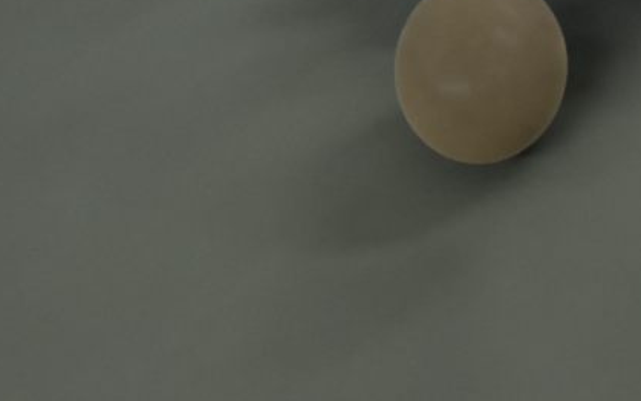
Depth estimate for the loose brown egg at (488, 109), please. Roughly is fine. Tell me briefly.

Around 17 cm.

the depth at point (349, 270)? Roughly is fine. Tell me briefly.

Around 19 cm.

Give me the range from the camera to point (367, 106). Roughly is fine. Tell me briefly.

Depth: 23 cm.

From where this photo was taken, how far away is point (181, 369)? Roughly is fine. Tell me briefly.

Depth: 20 cm.

